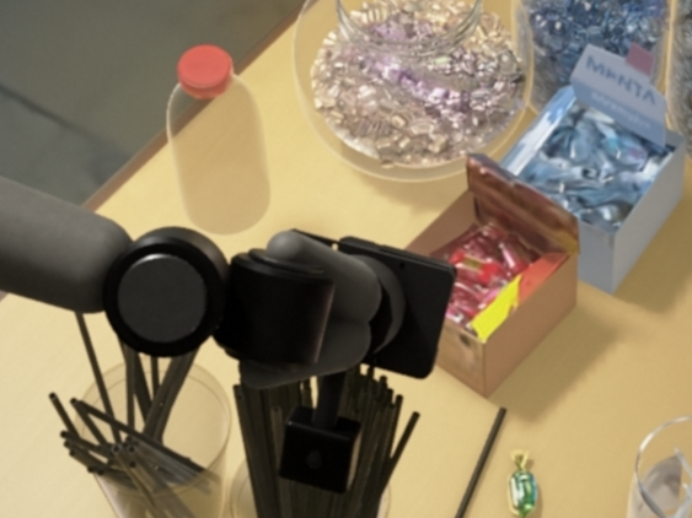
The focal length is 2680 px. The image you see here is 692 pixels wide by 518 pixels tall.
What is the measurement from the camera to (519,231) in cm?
198.9

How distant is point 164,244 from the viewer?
4.534 feet

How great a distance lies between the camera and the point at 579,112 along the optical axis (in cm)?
203.3

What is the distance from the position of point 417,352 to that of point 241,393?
0.271m

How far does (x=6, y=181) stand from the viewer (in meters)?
1.406

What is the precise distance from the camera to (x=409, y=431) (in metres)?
1.778

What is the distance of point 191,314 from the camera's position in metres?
1.382

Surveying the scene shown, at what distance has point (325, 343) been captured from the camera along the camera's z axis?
4.761 feet

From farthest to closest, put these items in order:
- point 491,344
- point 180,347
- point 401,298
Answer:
point 491,344, point 401,298, point 180,347

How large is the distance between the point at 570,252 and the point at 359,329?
1.710 feet

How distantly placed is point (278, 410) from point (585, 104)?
423 millimetres

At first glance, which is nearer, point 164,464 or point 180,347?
point 180,347

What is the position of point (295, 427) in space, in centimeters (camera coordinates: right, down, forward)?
(-2.9, 9.6, 152.2)

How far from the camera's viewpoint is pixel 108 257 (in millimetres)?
1390

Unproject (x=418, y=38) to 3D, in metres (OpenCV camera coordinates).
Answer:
(0.056, -0.171, 2.087)

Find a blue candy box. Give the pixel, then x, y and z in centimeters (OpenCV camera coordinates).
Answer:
[594,87], at (18.5, -12.8, 200.3)

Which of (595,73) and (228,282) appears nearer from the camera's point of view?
(228,282)

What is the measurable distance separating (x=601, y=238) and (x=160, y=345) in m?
0.646
